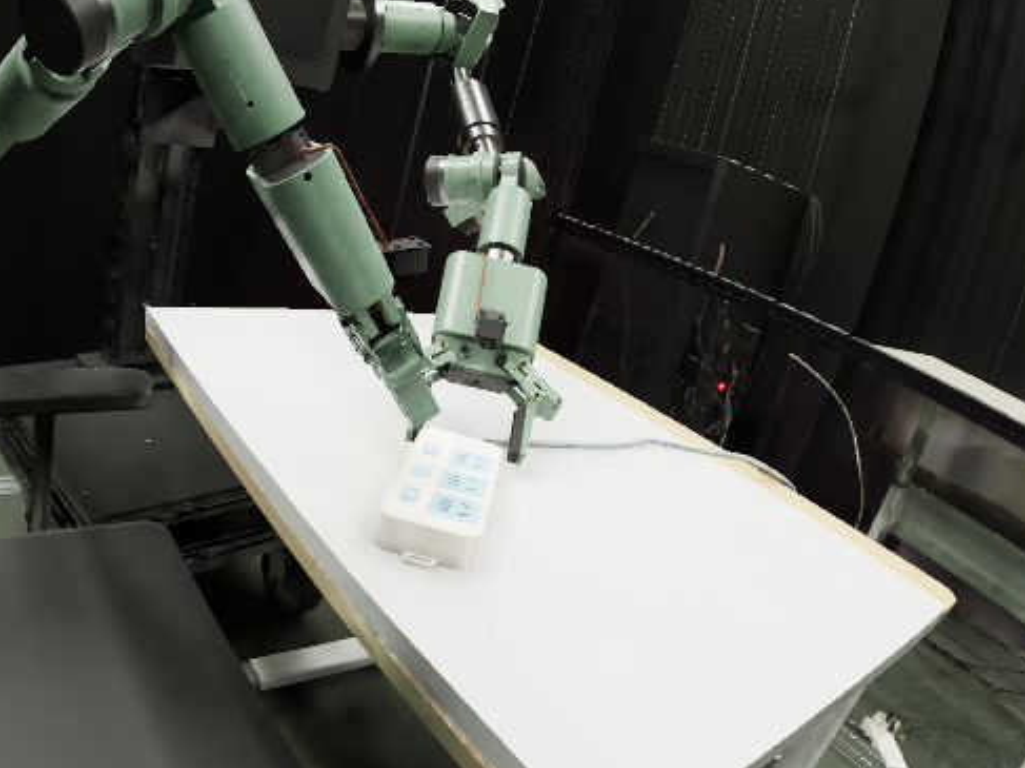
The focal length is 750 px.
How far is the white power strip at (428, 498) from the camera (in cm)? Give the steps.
Physical size ≈ 6.9 cm
Edge pixels: (389, 489), (488, 513)
Size in pixels = √((488 − 389)² + (513 − 489)²) = 102 px
Distance from the camera = focal length × physical size / size in pixels = 750 × 6.9 / 102 = 50.7 cm
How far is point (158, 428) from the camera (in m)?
1.153
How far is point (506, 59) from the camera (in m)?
1.989
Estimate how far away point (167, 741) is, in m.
0.523
